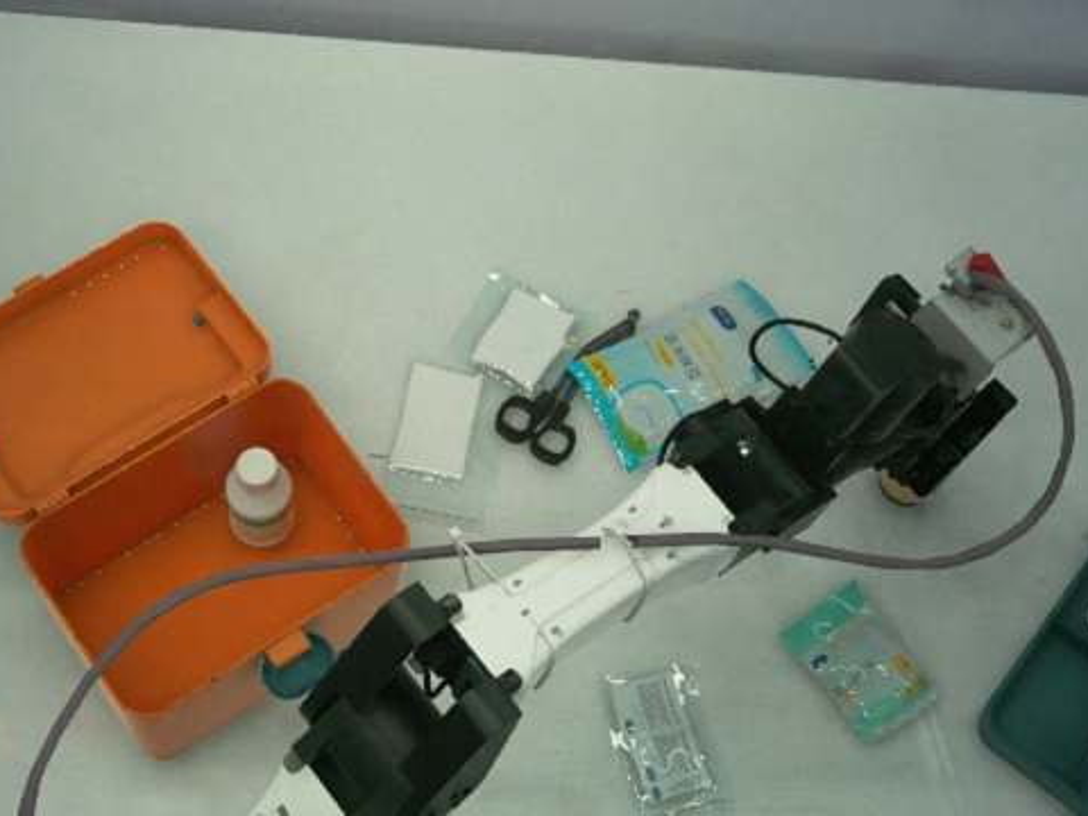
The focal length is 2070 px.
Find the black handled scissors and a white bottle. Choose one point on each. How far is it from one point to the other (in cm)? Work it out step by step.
Black handled scissors: at (536, 431), depth ≈ 151.8 cm
White bottle: at (250, 513), depth ≈ 141.0 cm
Offset across the image ≈ 20.1 cm
Depth offset = 151.8 - 141.0 = 10.8 cm
Distance = √(offset across the image² + depth offset²) = √(20.1² + 10.8²) = 22.8 cm
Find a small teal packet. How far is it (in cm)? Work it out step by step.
Location: (853, 674)
Opposite edges: (818, 607), (903, 722)
Size in pixels = √((903 - 818)² + (722 - 607)²) = 143 px
True size ≈ 9.9 cm
Depth = focal length · true size / size in pixels = 2070 · 9.9 / 143 = 143.3 cm
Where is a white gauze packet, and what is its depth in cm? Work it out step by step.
Location: (538, 357)
Opposite edges: (469, 309), (573, 360)
Size in pixels = √((573 - 469)² + (360 - 309)²) = 116 px
True size ≈ 8.9 cm
Depth = focal length · true size / size in pixels = 2070 · 8.9 / 116 = 158.8 cm
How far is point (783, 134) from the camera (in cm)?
164.9
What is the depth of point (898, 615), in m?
1.494
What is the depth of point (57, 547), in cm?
138.2
